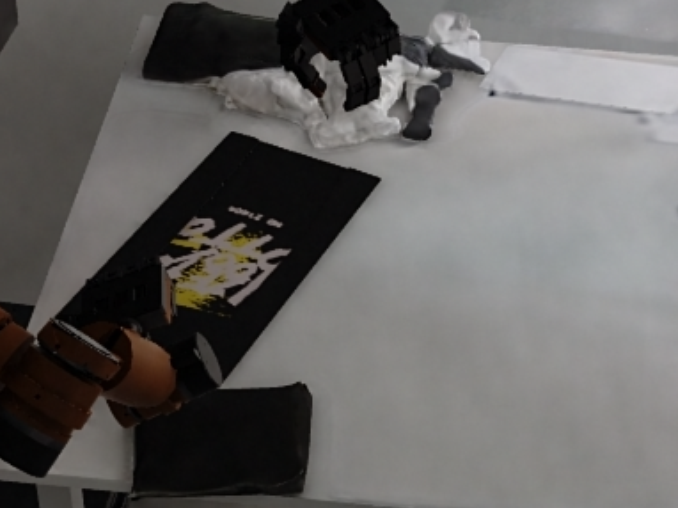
[request] Could you tell me how far apart the crumpled white cloth near (449, 32) and the white paper sheet near (577, 73) really are?
[reply] Straight line: 0.26 m.
[request] How far is the crumpled white cloth near (449, 32) from me, looking through this camera?
[reply] Estimated at 2.94 m.
[request] How far away does the spot at pixel (107, 205) sit from the point where this was shot?
[reply] Close to 2.57 m.
